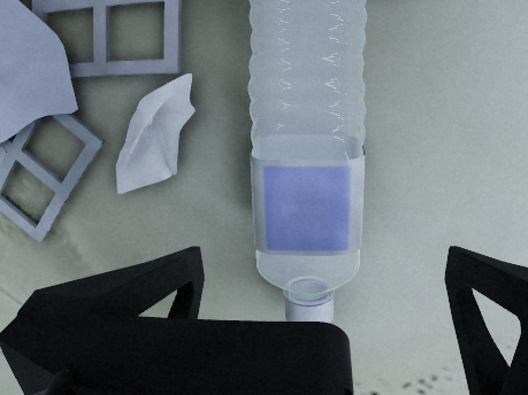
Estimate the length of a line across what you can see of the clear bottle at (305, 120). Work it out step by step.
Real span ≈ 4.8 cm
Opposite edges: (253, 120), (363, 120)
Apparent span = 363 − 253 = 110 px
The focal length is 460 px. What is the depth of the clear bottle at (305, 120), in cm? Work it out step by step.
Distance from the camera = focal length × real span / apparent span = 460 × 4.8 / 110 = 20.1 cm
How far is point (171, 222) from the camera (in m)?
0.262
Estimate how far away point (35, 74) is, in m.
0.211
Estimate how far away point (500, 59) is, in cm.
22.6
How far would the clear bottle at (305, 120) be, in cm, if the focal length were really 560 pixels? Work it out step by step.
Distance from the camera = focal length × real span / apparent span = 560 × 4.8 / 110 = 24.4 cm
